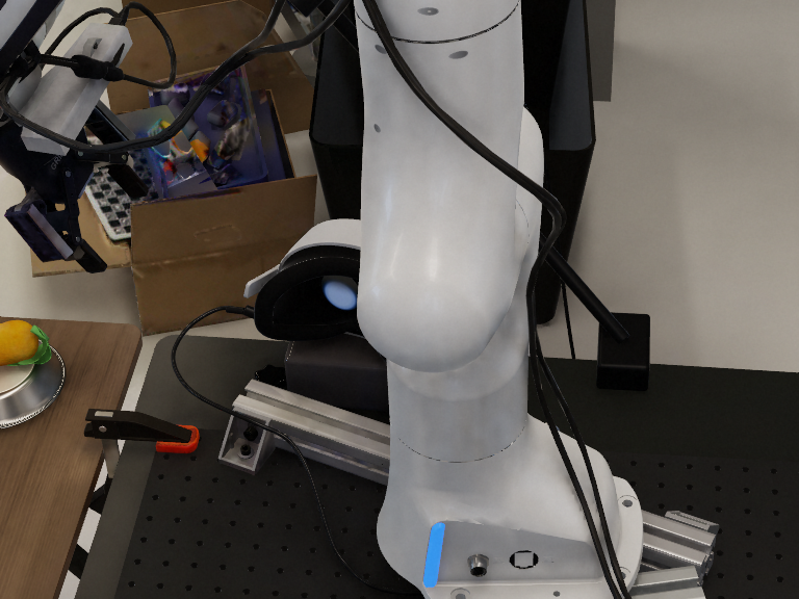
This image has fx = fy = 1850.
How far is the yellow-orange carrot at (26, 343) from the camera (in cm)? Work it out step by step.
True span: about 4.3 cm
Endpoints: (26, 321), (26, 365)
Span in the image = 365 - 321 = 44 px
Distance from the camera = focal length * true span / span in the image = 1850 * 4.3 / 44 = 180.8 cm
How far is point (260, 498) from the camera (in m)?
1.680
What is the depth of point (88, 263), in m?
1.632
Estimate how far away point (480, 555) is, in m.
1.488
